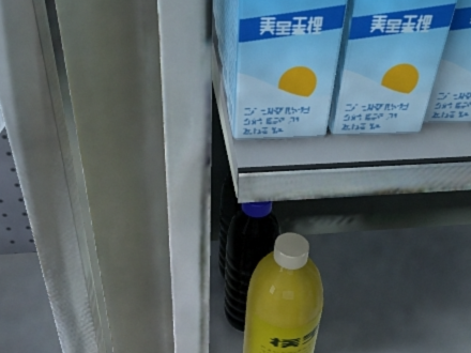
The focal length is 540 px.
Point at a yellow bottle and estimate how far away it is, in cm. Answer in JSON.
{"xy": [299, 289], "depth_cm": 50.0}
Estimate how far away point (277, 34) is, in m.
0.254
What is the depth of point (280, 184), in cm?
27.2
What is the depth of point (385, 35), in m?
0.262
